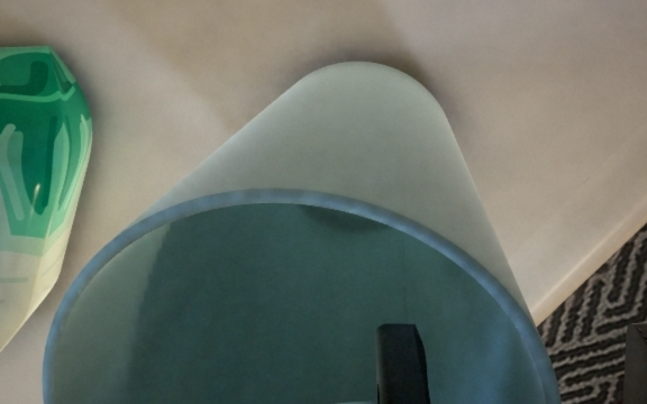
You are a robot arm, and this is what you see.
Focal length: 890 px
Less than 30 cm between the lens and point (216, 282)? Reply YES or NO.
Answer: YES.
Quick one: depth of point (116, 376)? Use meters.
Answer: 0.175 m.
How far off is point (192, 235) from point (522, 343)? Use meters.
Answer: 0.084 m.
